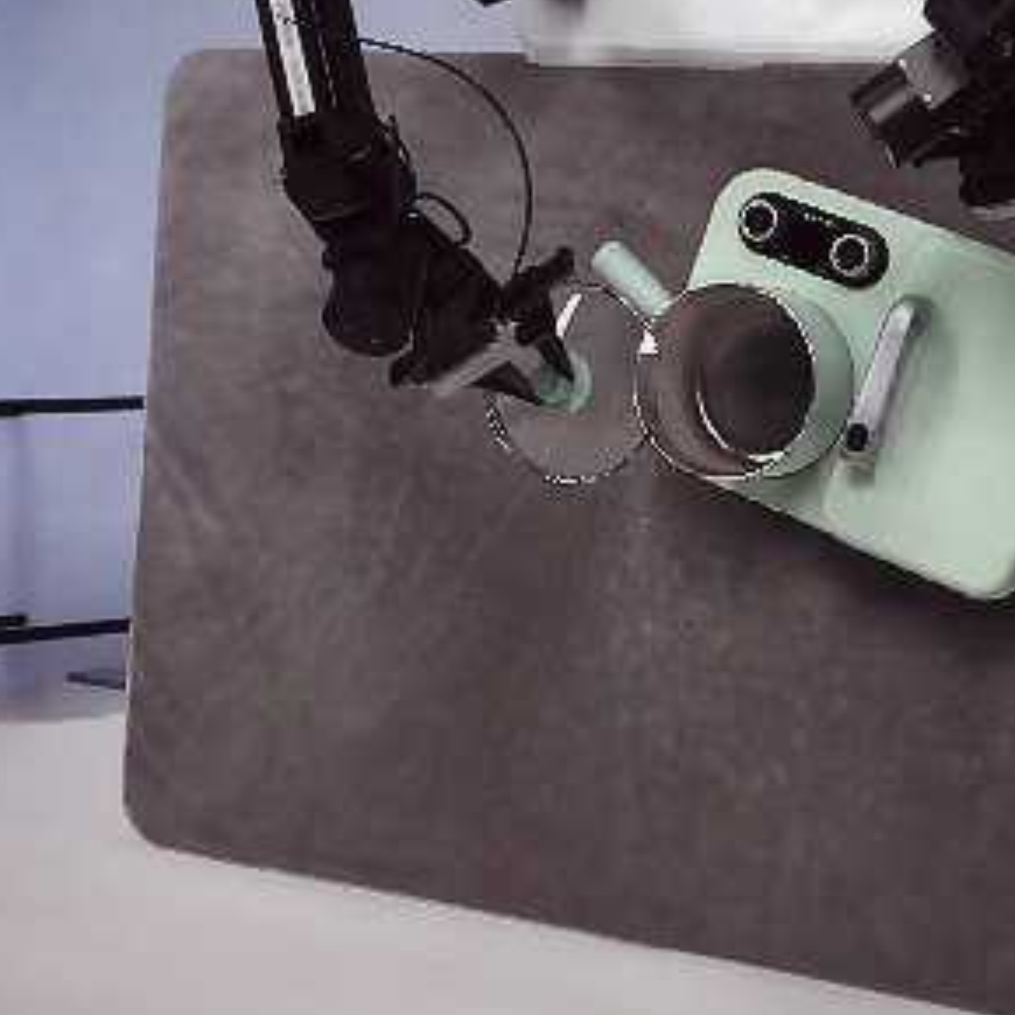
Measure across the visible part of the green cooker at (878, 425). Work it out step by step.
True span ≈ 25.6 cm
Edges: (838, 538), (949, 231)
Span in the image = √((949 − 838)² + (538 − 231)²) = 326 px
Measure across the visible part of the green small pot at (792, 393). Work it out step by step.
True span ≈ 15.8 cm
Edges: (682, 471), (737, 280)
Span in the image = √((737 − 682)² + (471 − 280)²) = 199 px
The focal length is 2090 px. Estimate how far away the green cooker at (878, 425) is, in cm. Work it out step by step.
Depth = focal length × true span ÷ span in the image = 2090 × 25.6 ÷ 326 = 164.1 cm
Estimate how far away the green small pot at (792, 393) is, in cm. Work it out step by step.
Depth = focal length × true span ÷ span in the image = 2090 × 15.8 ÷ 199 = 165.9 cm
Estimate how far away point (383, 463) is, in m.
1.932
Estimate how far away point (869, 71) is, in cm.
173.3
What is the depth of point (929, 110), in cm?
135.5
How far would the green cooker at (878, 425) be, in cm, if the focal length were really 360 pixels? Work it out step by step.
Depth = focal length × true span ÷ span in the image = 360 × 25.6 ÷ 326 = 28.3 cm
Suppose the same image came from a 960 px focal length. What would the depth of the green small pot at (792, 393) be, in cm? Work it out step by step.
Depth = focal length × true span ÷ span in the image = 960 × 15.8 ÷ 199 = 76.2 cm
